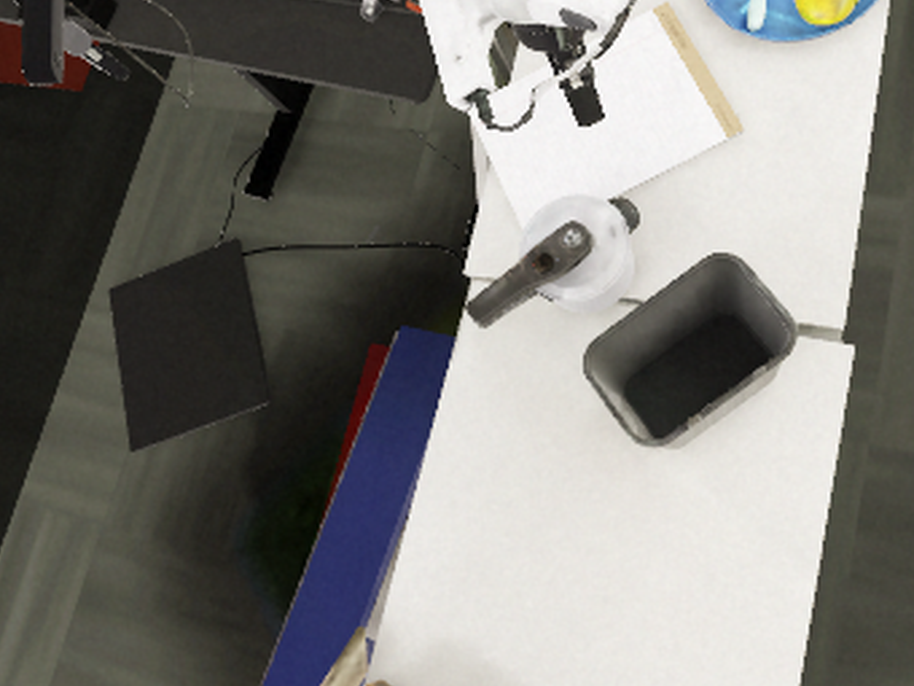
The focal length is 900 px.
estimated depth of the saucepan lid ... 1017 mm.
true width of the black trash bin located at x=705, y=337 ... 196 mm.
